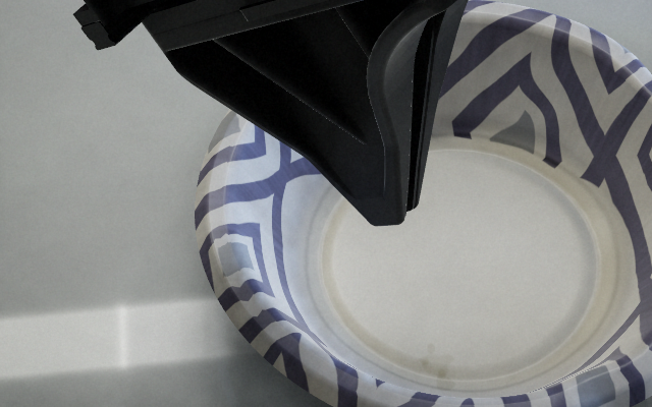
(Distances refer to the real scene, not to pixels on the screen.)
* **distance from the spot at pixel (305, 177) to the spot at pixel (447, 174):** 4.5 cm
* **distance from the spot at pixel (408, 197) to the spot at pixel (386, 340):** 5.9 cm
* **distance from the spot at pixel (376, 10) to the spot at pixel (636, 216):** 15.6 cm
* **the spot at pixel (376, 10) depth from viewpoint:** 32.0 cm
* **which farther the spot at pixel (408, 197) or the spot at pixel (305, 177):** the spot at pixel (305, 177)
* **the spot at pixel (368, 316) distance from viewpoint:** 43.6 cm
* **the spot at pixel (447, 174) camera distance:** 46.7 cm
